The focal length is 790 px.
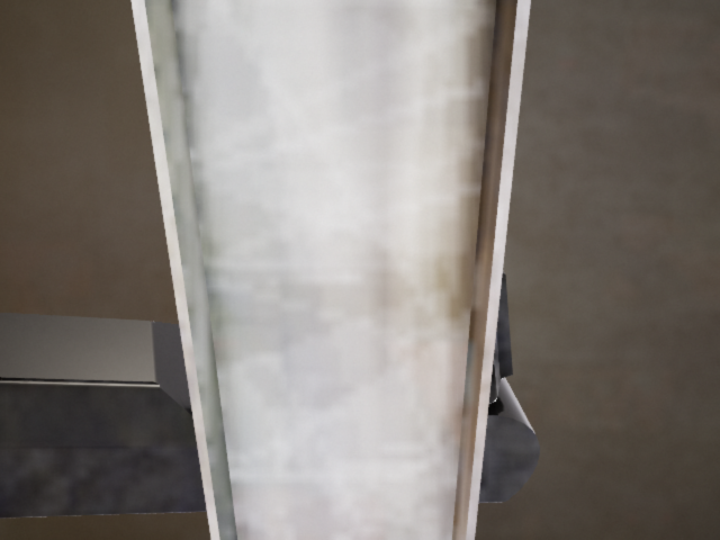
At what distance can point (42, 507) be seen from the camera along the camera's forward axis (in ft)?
1.211

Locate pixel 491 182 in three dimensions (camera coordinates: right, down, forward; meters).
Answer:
(0.022, -0.014, 0.130)

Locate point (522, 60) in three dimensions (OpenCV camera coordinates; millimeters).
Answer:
(23, -30, 112)

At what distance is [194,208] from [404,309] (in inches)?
1.76

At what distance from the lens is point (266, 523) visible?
0.606 ft

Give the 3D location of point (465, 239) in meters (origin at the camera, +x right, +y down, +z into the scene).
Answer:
(0.019, -0.006, 0.146)

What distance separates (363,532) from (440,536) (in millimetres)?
18

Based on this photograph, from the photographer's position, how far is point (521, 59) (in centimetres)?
11.2

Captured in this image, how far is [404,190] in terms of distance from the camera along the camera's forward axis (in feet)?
0.462

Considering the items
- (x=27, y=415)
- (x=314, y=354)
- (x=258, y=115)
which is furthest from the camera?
(x=27, y=415)

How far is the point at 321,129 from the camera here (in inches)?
5.30

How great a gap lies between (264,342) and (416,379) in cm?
3.2

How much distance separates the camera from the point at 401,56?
12.8 cm

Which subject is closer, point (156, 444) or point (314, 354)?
point (314, 354)

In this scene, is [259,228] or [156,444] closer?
[259,228]

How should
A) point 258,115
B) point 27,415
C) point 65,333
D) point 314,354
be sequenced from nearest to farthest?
point 258,115 → point 314,354 → point 27,415 → point 65,333

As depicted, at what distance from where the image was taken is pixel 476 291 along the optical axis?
0.482ft

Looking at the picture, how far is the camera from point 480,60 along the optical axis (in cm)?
12.9

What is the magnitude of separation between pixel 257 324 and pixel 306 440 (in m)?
0.032

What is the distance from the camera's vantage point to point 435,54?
12.8 cm

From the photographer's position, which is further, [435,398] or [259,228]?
[435,398]

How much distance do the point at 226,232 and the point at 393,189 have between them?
0.103ft

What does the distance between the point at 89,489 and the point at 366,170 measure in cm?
29.0
